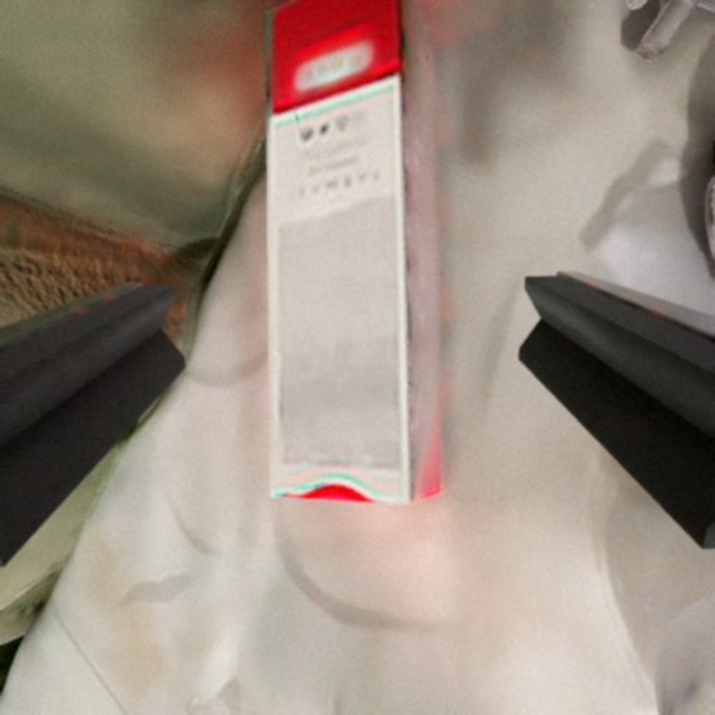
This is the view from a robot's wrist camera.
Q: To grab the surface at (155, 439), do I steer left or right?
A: left
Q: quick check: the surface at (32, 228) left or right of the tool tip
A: left
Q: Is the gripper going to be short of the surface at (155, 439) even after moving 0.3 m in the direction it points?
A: Nope
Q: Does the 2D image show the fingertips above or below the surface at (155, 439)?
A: Above
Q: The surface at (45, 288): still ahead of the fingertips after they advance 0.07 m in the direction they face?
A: Yep
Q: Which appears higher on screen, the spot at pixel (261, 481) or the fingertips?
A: The fingertips
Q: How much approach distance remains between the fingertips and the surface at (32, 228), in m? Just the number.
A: 0.117
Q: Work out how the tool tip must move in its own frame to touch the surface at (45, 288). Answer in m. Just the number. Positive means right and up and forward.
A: (-0.136, -0.013, 0.096)
